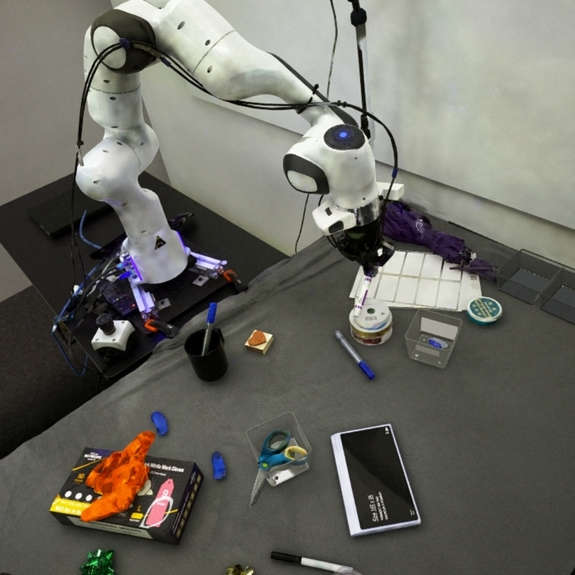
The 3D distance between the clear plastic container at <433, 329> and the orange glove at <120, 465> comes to seventy-two centimetres.
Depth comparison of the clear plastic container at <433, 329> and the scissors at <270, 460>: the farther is the clear plastic container.
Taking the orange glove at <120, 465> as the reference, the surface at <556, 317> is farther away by twenty-four centimetres.
